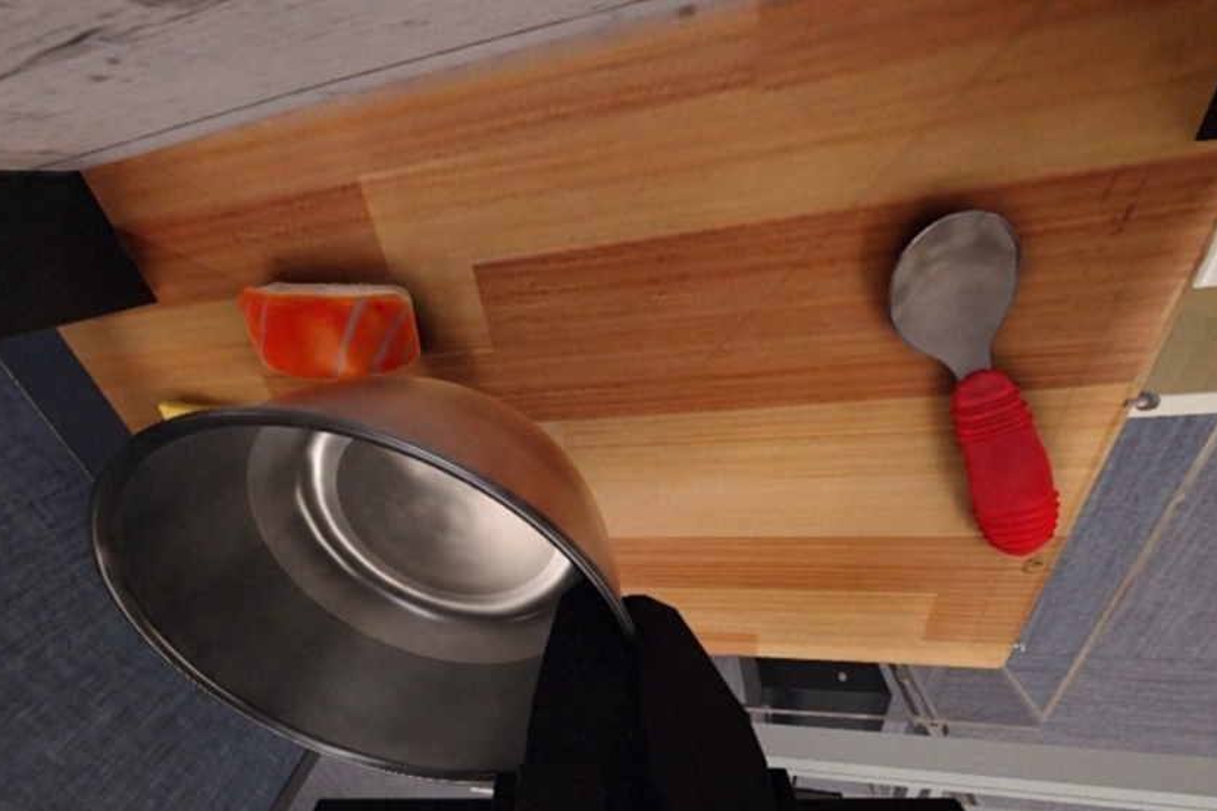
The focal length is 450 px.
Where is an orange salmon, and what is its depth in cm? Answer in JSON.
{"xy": [385, 322], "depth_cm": 14.5}
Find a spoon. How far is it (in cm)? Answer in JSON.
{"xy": [1004, 476], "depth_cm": 14.1}
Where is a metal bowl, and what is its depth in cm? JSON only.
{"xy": [291, 514], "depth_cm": 13.5}
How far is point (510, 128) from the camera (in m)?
0.13
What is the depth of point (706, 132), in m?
0.12
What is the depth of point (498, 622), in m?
0.15
